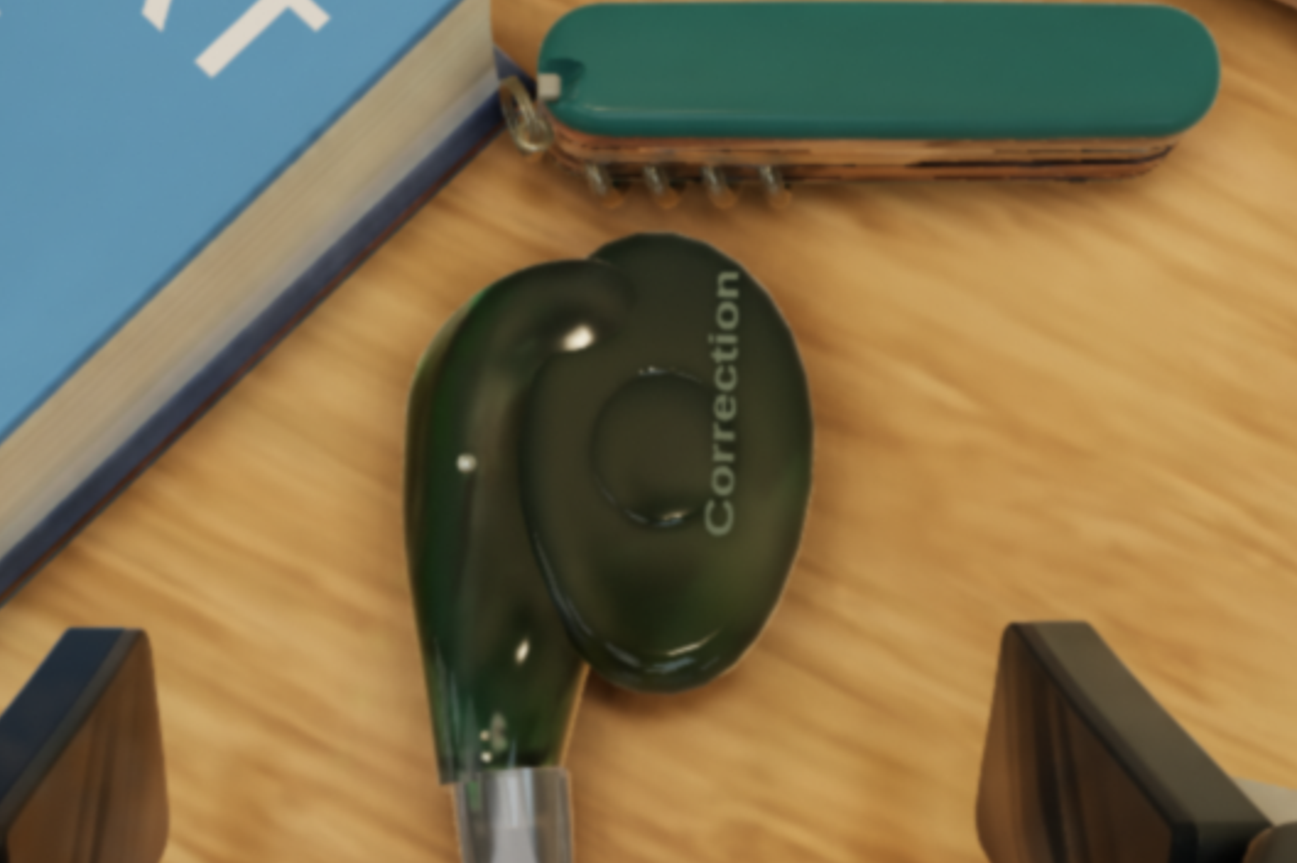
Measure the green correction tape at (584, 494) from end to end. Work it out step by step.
Real span ≈ 5.5 cm
Endpoints: (574, 257), (640, 693)
Span in pixels = √((640 - 574)² + (693 - 257)²) = 441 px
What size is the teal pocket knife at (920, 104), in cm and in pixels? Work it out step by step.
Real span ≈ 9.1 cm
Endpoints: (500, 104), (1213, 104)
Span in pixels = 1213 - 500 = 713 px
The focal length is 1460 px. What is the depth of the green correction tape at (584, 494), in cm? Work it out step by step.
Depth = focal length · real span / span in pixels = 1460 · 5.5 / 441 = 18.2 cm
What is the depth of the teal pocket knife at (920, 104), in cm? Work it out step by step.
Depth = focal length · real span / span in pixels = 1460 · 9.1 / 713 = 18.6 cm
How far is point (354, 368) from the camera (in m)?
0.200
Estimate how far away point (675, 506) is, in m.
0.175
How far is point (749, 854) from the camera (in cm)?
19.1
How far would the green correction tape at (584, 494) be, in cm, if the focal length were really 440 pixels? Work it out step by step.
Depth = focal length · real span / span in pixels = 440 · 5.5 / 441 = 5.5 cm
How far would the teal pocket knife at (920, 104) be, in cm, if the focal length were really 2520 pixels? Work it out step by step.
Depth = focal length · real span / span in pixels = 2520 · 9.1 / 713 = 32.2 cm
